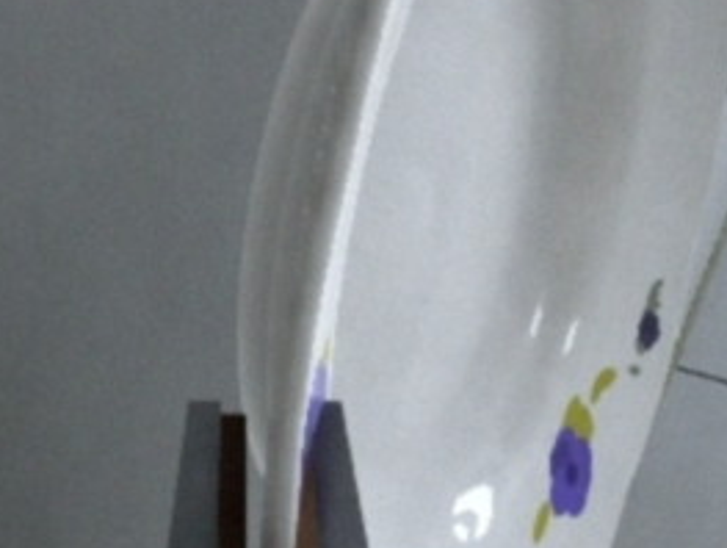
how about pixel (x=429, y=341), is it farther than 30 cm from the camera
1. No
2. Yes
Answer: 1
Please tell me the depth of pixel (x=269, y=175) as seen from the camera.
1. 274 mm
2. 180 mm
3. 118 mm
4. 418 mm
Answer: 2
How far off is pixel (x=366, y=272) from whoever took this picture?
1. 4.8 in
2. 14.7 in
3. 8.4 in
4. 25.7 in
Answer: 3
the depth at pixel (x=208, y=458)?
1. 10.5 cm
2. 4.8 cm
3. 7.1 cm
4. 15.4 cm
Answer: 4
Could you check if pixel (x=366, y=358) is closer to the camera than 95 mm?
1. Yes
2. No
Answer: 2
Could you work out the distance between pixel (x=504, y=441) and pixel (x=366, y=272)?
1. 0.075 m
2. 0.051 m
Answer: 1
